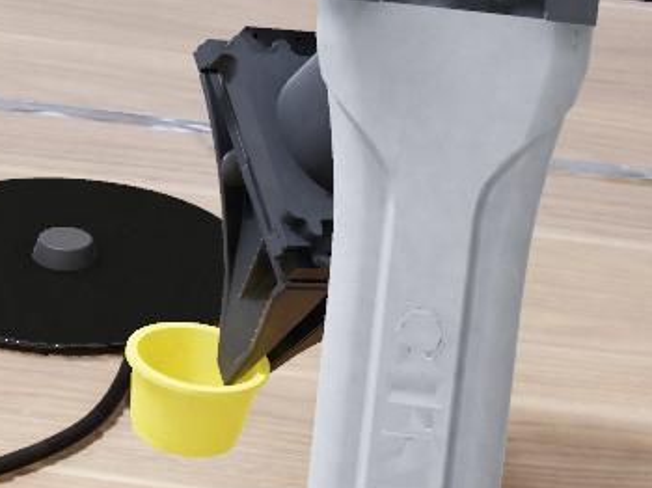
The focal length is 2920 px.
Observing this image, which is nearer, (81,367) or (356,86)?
(356,86)

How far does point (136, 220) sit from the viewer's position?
53.86 inches

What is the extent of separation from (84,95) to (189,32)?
11.3cm

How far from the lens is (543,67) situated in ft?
2.254

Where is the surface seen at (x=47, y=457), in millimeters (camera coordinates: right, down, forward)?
(-111, 85, 1168)

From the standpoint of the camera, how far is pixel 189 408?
1080 millimetres

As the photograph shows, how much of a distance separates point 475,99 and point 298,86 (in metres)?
0.360

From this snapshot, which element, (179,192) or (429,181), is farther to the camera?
(179,192)

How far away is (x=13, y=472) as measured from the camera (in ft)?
3.810

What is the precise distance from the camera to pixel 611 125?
1536mm

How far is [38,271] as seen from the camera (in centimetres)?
131.2

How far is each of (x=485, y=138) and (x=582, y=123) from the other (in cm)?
85.0

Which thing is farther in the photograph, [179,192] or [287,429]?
[179,192]

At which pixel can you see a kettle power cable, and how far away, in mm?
(97, 420), 1191 mm

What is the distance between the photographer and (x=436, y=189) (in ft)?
2.276

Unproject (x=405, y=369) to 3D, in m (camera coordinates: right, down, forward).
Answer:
(0.019, 0.030, 0.702)

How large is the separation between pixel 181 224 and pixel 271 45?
0.298m

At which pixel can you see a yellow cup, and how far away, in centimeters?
(174, 362), 112.1 centimeters

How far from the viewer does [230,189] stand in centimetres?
109.2
